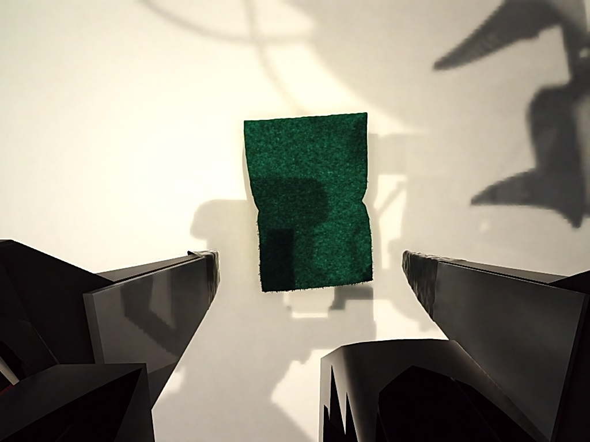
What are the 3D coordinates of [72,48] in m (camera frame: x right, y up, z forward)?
(-0.140, 0.109, 0.141)

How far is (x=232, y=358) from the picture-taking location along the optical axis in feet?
0.561

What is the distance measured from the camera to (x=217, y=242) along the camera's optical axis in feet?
0.525

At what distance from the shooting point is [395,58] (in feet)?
0.497

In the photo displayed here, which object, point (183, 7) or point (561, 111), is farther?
point (561, 111)

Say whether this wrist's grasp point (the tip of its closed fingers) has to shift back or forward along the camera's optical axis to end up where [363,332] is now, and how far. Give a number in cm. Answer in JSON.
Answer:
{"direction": "forward", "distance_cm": 6.3}

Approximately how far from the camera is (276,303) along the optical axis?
168 millimetres

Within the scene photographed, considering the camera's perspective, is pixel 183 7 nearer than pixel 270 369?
Yes

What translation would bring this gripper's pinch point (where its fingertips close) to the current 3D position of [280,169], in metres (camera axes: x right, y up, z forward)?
(-0.017, 0.052, 0.016)

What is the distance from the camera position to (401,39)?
0.493 feet

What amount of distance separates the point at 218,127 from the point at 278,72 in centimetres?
5.4

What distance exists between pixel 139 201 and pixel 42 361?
155mm

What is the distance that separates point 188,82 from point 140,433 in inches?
7.07

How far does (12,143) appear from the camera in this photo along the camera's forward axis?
5.74 inches

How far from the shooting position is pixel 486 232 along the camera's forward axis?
169mm

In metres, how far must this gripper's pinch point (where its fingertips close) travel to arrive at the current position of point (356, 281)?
0.040

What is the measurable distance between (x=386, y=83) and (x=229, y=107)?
108mm

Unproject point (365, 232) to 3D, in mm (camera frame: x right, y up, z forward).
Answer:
(42, -7, 133)

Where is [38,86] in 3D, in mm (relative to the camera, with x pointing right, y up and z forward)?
(-164, 86, 143)

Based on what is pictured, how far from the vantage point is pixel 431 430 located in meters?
0.012

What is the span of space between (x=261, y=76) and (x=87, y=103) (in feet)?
0.373

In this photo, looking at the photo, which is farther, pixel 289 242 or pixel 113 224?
pixel 113 224

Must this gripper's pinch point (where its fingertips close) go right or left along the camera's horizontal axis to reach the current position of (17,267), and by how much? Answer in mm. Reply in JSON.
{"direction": "left", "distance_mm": 53}

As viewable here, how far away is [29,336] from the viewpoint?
2.4 centimetres

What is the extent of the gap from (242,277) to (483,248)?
184mm
